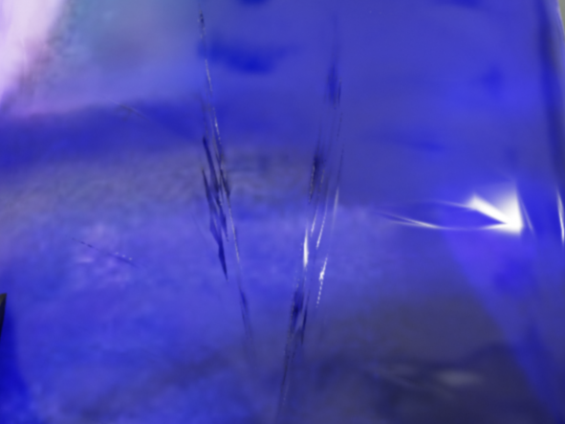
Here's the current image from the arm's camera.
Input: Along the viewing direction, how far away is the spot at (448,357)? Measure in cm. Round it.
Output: approx. 8 cm
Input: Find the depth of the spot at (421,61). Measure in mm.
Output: approx. 89 mm
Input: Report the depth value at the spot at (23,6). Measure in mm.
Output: approx. 94 mm
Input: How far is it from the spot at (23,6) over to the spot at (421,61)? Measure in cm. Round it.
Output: approx. 5 cm
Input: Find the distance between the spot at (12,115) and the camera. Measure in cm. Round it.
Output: approx. 9 cm
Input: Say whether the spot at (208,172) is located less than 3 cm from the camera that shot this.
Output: nope
